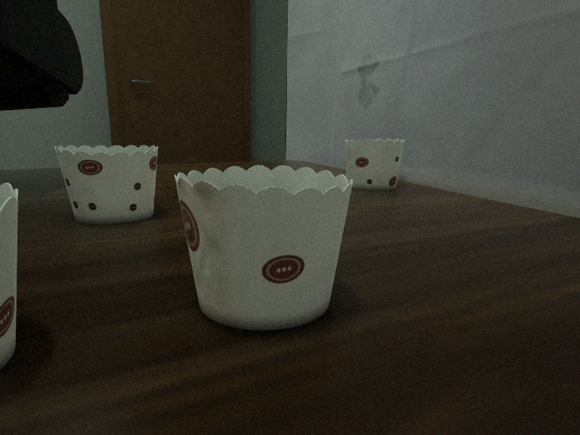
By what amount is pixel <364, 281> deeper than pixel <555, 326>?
~3.5cm.

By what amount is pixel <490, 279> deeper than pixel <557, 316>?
~3.2cm.

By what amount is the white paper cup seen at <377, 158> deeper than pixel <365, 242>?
~15.8cm.

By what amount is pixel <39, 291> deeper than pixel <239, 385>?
~5.2cm.

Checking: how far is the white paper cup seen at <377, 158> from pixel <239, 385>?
~30.9cm.

